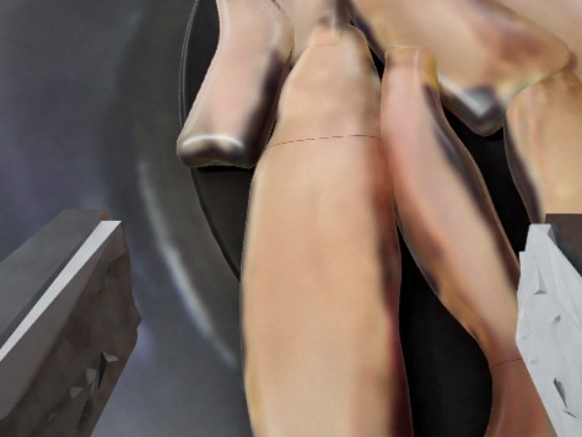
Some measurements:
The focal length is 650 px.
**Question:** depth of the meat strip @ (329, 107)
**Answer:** 0.172 m

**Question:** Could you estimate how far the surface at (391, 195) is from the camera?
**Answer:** 0.159 m

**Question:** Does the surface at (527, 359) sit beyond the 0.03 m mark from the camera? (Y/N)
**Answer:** Y

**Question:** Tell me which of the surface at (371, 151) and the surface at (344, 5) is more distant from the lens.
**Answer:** the surface at (344, 5)

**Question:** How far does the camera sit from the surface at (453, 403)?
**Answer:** 0.141 m

